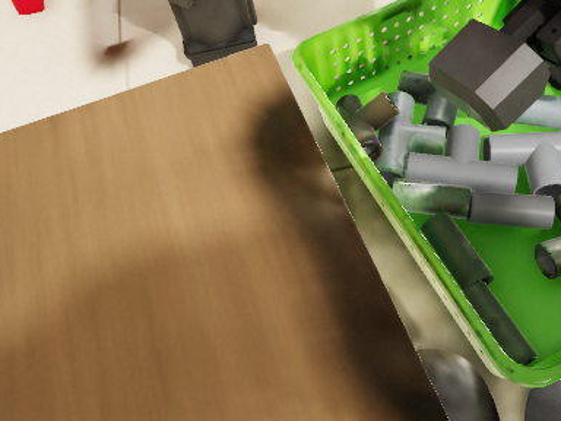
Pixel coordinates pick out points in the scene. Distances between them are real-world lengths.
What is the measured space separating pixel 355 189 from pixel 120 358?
22.5cm

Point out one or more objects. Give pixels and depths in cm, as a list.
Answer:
- grey tee pipe fitting (433, 170): 37.7 cm

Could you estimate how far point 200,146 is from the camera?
29.8cm

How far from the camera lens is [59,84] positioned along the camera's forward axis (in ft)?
1.685

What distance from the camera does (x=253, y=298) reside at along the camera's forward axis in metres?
0.248

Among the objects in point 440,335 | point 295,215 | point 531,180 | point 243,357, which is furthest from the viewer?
point 531,180

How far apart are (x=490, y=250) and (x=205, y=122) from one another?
8.32 inches

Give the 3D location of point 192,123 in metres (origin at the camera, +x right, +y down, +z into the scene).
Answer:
(-0.050, -0.050, 0.308)

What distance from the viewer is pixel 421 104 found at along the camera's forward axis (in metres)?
0.430

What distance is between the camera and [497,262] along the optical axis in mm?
359

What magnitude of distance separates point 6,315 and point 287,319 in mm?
136

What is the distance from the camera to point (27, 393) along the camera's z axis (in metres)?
0.242

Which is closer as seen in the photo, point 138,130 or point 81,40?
point 138,130

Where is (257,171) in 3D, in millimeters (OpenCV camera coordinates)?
(-12, -20, 284)

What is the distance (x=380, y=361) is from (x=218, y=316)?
0.248 feet

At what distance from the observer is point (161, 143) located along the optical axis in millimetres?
303

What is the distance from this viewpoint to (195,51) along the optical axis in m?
0.474

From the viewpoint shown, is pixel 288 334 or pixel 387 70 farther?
pixel 387 70
